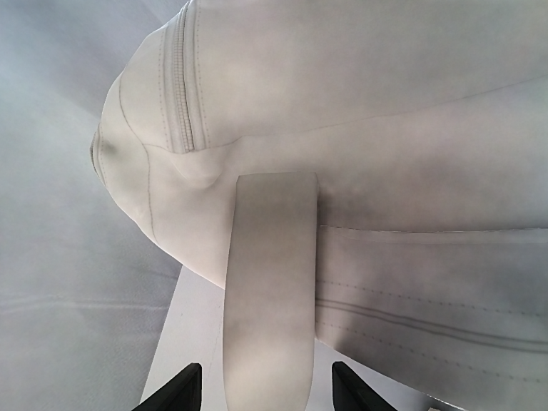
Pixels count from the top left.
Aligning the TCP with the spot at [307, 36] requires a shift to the right.
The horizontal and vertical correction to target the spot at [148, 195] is 8 cm left and 9 cm up.
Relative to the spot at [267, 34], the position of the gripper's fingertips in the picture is lower.
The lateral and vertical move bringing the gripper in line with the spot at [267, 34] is 0 cm right and 18 cm up.
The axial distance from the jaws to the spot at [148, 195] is 5 cm.
